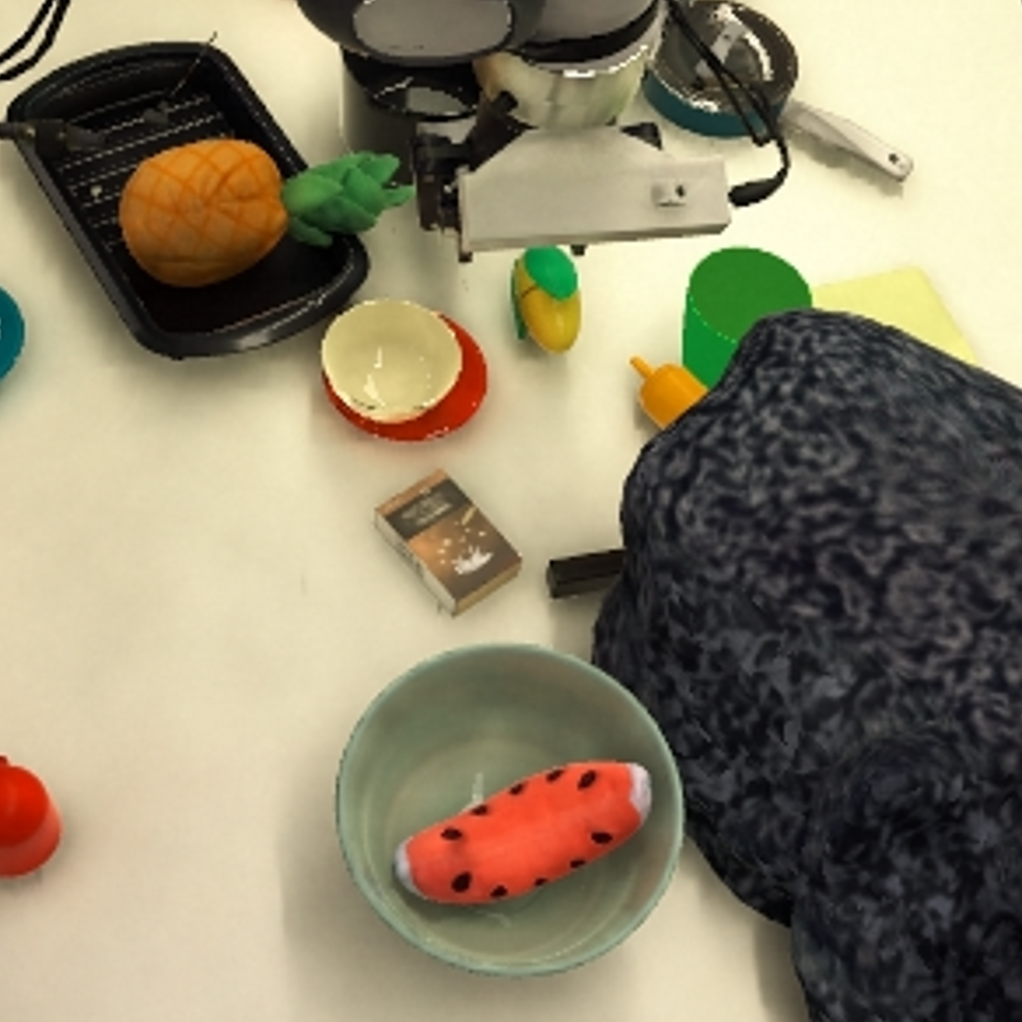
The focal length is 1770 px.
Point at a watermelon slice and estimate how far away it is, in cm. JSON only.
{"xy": [537, 824], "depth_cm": 86.6}
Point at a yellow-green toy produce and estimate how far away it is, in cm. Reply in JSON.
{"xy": [558, 323], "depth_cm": 108.4}
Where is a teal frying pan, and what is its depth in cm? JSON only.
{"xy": [866, 152], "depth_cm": 123.5}
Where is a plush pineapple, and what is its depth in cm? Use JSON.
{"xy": [204, 236], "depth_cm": 104.6}
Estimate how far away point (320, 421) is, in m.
1.054
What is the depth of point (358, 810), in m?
0.849
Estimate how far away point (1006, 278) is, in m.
1.219
